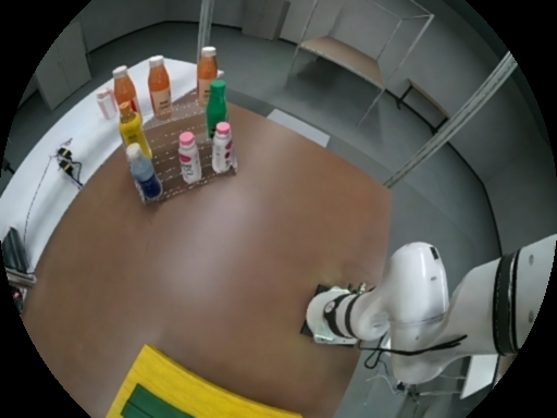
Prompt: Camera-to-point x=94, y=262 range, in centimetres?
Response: The camera is 39.4 cm from point x=94, y=262.

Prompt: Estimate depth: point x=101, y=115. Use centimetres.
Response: That's 62.8 cm.

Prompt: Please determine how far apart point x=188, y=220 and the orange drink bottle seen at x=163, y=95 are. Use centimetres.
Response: Estimated: 38.2 cm.

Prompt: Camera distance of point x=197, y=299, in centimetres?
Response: It's roughly 46.0 cm from the lens.

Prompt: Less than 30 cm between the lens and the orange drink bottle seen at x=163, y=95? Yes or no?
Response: no

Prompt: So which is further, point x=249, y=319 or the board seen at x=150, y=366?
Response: Point x=249, y=319 is further.

